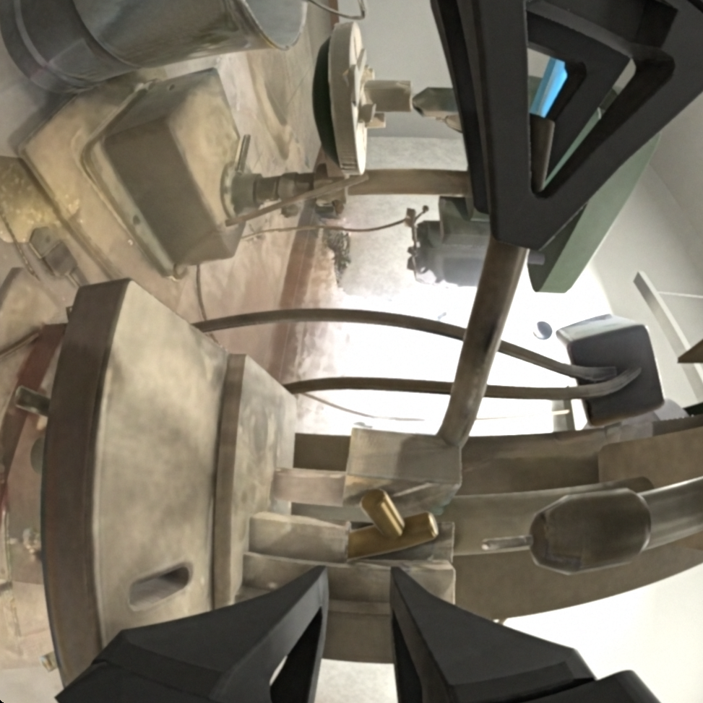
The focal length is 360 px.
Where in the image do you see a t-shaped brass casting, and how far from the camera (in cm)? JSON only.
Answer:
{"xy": [386, 516], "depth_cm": 12.0}

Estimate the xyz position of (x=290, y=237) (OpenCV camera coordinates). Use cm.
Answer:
(-31.2, -57.3, 175.1)

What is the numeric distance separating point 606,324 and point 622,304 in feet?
5.311

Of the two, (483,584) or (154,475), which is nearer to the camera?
(154,475)

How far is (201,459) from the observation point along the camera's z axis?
11.7 cm

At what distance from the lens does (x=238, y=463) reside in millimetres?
127

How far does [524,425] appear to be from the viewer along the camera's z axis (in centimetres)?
126.8

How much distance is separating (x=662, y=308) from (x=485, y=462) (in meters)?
1.338

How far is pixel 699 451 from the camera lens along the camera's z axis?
0.518 feet

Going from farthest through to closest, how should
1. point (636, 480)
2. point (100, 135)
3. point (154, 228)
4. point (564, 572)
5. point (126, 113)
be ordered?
point (154, 228), point (126, 113), point (100, 135), point (636, 480), point (564, 572)

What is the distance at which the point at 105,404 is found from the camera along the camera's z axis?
7.1 centimetres

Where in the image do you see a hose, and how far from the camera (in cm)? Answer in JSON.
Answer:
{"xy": [451, 329], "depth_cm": 26.1}

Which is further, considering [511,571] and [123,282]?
[511,571]

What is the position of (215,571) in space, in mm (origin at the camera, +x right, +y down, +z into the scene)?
(-51, 82, 112)

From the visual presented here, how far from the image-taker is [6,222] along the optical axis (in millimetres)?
313

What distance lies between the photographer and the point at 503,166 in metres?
0.069

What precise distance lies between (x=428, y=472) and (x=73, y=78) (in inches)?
25.82

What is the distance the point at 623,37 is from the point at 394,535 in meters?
0.165

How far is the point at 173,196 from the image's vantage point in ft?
1.761
